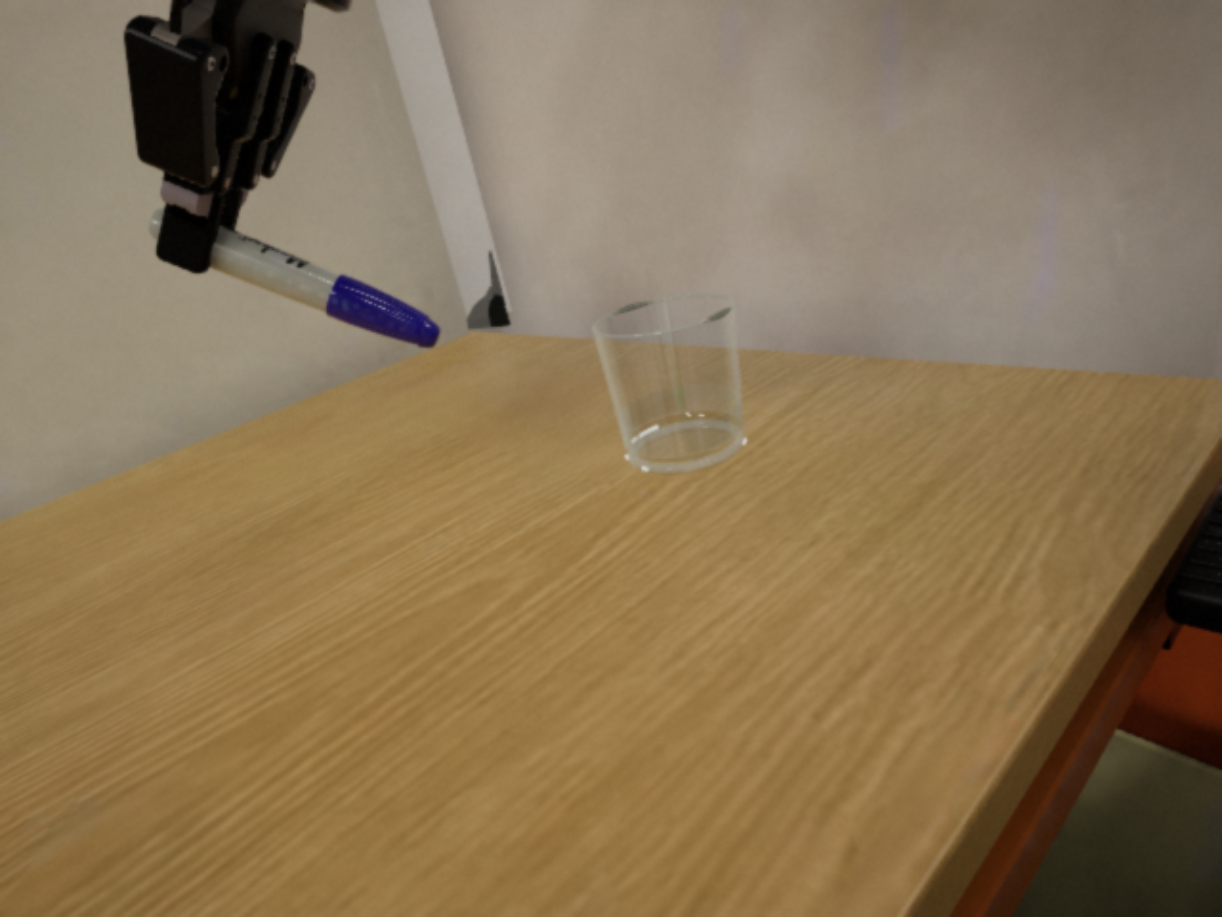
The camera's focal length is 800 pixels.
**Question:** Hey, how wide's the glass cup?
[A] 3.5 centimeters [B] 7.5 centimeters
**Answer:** B

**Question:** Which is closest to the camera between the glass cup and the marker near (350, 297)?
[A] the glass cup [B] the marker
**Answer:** B

